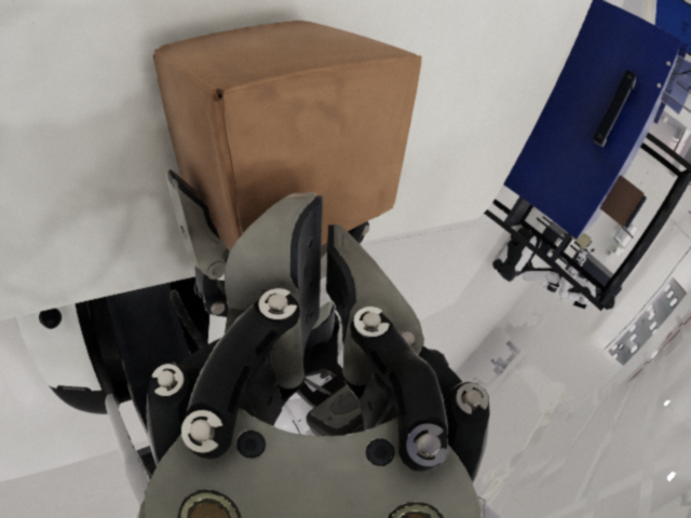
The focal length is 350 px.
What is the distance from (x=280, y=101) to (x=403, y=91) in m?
0.052

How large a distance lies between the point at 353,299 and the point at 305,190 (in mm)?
44

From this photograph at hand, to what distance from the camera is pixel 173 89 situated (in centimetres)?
10.6

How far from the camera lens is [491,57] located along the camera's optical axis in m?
0.276

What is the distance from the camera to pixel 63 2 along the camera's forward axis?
0.245 feet

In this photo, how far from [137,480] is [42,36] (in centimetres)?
51.7

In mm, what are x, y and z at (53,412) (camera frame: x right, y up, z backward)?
(-1272, -670, -1026)

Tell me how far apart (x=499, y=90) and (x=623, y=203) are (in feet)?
1.383

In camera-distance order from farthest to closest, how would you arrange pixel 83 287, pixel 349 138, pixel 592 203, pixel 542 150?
pixel 542 150 → pixel 592 203 → pixel 83 287 → pixel 349 138

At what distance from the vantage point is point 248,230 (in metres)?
0.083

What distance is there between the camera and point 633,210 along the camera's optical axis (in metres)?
0.502

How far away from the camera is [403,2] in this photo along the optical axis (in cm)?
17.9

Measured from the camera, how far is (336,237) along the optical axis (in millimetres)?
112

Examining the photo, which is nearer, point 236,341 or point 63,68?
point 236,341

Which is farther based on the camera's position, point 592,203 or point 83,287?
point 592,203

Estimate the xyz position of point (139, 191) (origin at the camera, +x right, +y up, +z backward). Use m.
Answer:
(-0.107, 0.035, -0.156)

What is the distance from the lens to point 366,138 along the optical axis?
121mm
